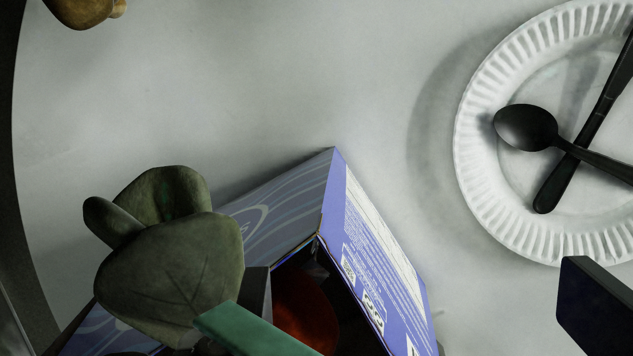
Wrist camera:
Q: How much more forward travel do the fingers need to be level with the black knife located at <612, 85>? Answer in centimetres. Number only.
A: 25.6
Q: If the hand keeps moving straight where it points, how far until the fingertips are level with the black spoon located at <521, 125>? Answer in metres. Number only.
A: 0.274
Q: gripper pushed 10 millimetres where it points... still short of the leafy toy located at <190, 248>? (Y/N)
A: Y.
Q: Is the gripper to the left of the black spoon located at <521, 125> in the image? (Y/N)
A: Y.
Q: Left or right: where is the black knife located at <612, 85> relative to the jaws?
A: right
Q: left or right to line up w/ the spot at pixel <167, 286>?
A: left
